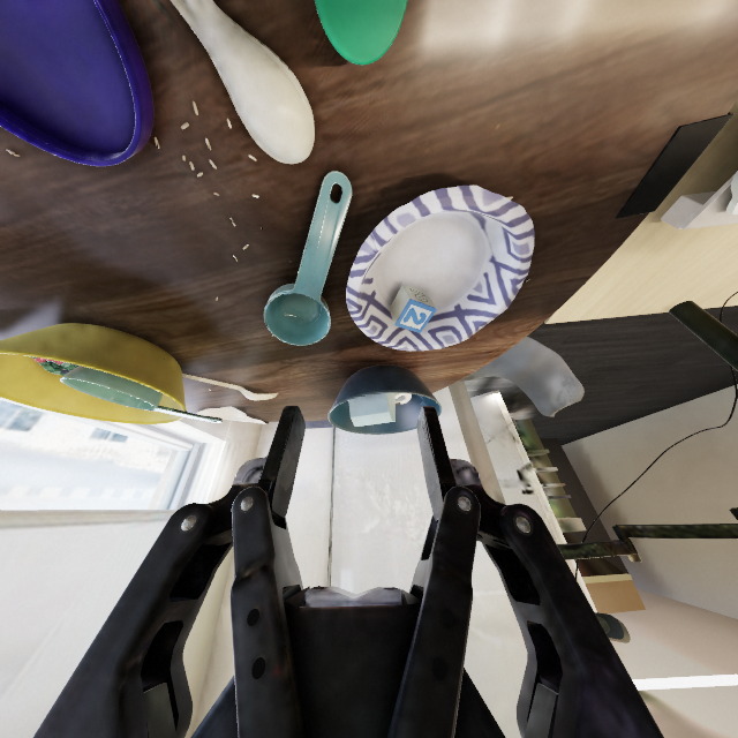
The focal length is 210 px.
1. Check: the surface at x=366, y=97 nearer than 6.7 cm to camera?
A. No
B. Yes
A
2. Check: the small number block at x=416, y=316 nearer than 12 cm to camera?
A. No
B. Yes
A
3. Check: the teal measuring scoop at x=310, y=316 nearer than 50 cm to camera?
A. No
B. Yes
B
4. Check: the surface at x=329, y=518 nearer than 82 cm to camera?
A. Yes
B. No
B
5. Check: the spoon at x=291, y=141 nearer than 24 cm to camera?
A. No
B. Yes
B
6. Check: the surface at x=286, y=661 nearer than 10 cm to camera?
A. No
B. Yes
B
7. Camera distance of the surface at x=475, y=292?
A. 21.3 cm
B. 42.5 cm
A
